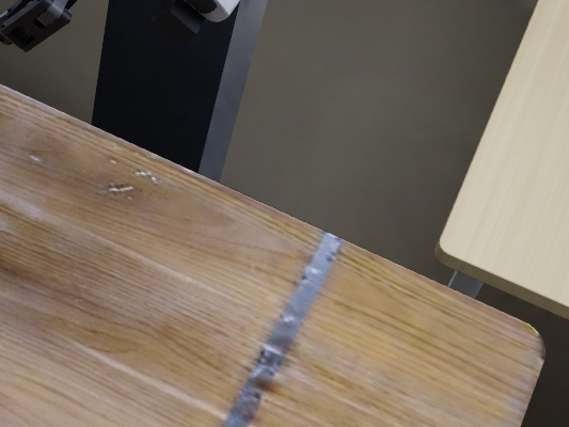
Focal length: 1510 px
Comparing pixel x=344, y=395 with pixel x=520, y=84, the nearer to the camera is pixel x=344, y=395.
Pixel x=73, y=149 and pixel x=457, y=94 differ in depth, and the closer of them is pixel x=73, y=149.
The straight-line distance between pixel x=344, y=395 and pixel x=457, y=94 is 1.48 m.
Along the camera's viewing axis, pixel x=535, y=358 is 1.35 m out.
Pixel x=63, y=177 appears at a camera distance of 1.37 m.
The z-distance from the camera to pixel x=161, y=313 is 1.30 m.
In the real scene, pixel x=520, y=84 and pixel x=535, y=358 are separated by 0.62 m, point to point.
